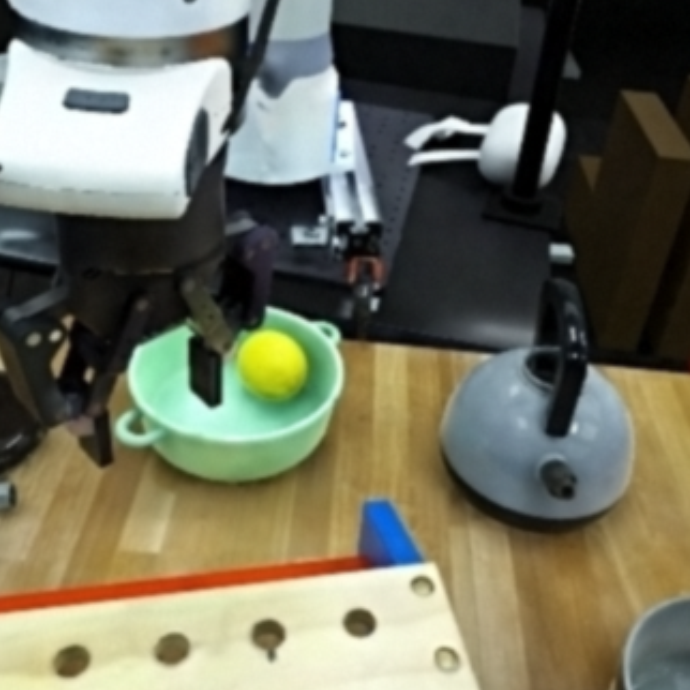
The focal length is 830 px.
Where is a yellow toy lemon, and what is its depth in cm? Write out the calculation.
Position in the image: (286, 365)
Endpoints: (237, 365), (305, 365)
Span in the image = 305 - 237 = 68 px
True span ≈ 5.2 cm
Distance from the camera = focal length * true span / span in the image = 830 * 5.2 / 68 = 63.5 cm
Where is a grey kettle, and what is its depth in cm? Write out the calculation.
Position in the image: (577, 453)
Endpoints: (483, 362), (627, 484)
Span in the image = sqrt((627 - 483)^2 + (484 - 362)^2) = 189 px
True span ≈ 12.7 cm
Distance from the camera = focal length * true span / span in the image = 830 * 12.7 / 189 = 55.8 cm
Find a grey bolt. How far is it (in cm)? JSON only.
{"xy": [3, 491], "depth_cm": 53.9}
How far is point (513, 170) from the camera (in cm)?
95.4
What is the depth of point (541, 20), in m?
1.644
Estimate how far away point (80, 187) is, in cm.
25.9
